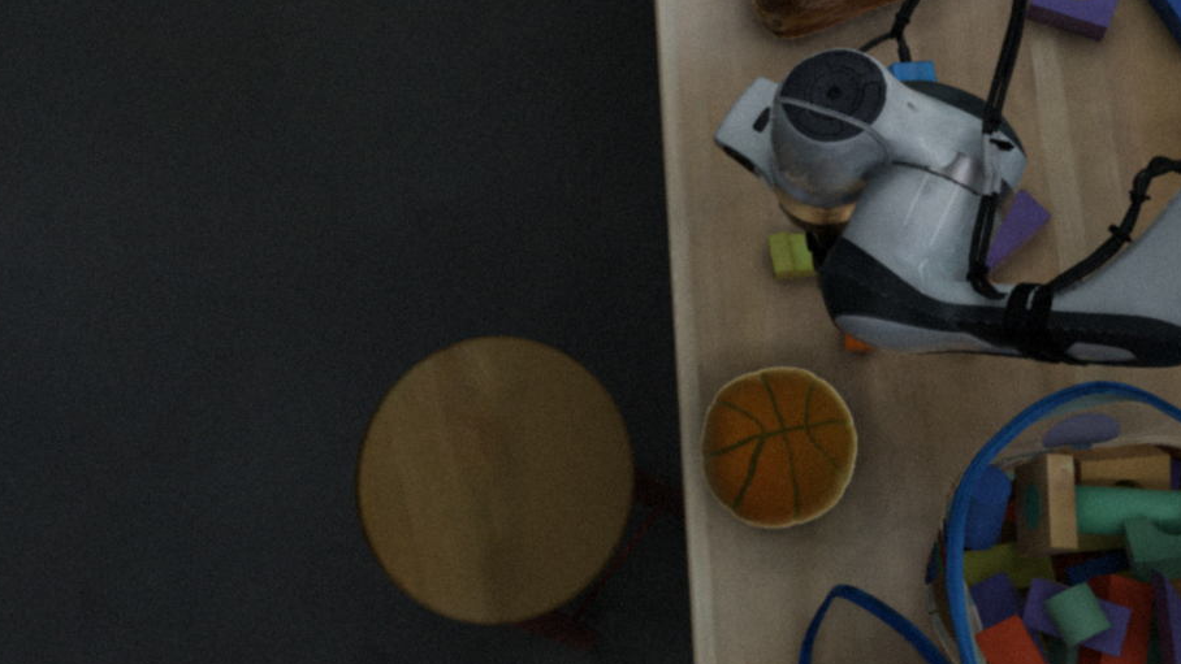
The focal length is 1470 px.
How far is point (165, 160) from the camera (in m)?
2.643
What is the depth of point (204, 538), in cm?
245.0
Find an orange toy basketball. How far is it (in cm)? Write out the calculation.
Position in the image: (769, 463)
Endpoints: (779, 367), (779, 527)
Apparent size = 527 - 367 = 160 px
Physical size ≈ 13.8 cm
Distance from the camera = focal length · physical size / apparent size = 1470 · 13.8 / 160 = 126.8 cm
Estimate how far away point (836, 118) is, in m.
0.978
